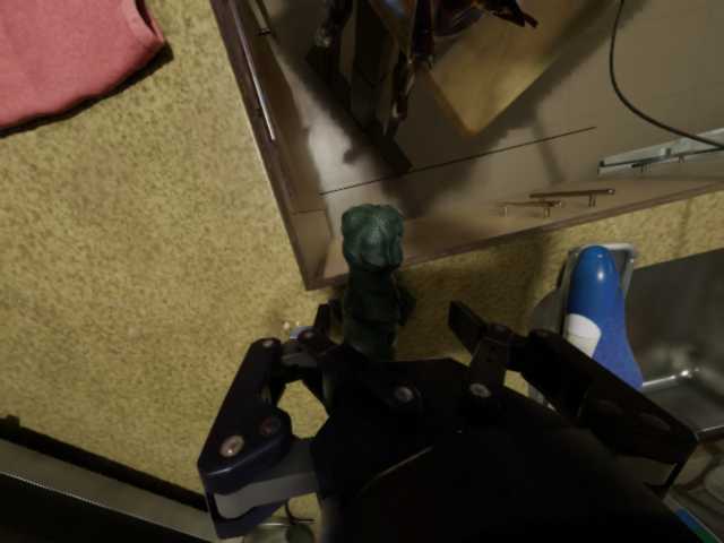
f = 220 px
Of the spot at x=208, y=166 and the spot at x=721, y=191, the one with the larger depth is the spot at x=721, y=191.
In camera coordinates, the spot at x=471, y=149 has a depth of 41 inches.
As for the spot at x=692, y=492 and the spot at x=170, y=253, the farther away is the spot at x=692, y=492.
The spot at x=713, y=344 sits 20 inches from the camera.
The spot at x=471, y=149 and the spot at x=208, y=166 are 45 inches apart.
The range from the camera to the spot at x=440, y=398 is 3 inches.
